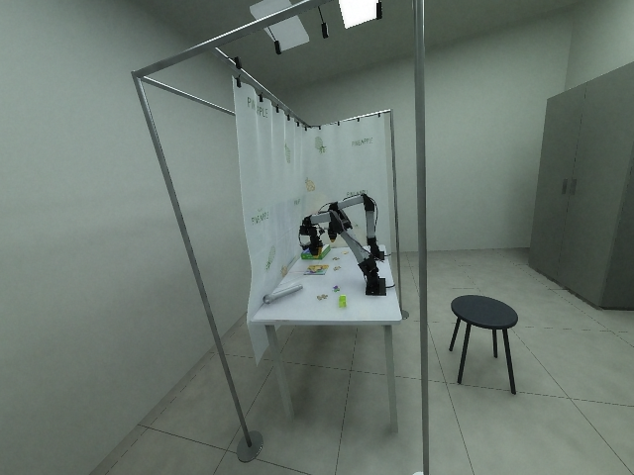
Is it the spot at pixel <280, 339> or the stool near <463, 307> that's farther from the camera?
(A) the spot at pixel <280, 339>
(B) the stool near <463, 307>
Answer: (A) the spot at pixel <280, 339>
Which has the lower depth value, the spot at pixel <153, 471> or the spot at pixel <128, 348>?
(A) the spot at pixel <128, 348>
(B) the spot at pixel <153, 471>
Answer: (B) the spot at pixel <153, 471>
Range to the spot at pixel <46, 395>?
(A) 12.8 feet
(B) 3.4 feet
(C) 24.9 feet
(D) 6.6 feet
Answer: (B) 3.4 feet
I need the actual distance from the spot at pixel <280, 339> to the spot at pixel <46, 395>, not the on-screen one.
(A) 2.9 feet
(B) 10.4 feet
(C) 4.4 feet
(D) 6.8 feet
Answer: (C) 4.4 feet
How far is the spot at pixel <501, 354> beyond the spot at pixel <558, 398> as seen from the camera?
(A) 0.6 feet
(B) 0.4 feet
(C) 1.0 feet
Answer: (C) 1.0 feet
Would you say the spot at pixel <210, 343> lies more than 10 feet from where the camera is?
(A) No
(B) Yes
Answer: (A) No
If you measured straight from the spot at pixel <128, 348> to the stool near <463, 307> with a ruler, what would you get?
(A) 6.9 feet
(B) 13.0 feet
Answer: (A) 6.9 feet
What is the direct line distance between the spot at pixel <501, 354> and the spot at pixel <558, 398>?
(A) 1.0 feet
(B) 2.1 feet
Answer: (A) 1.0 feet
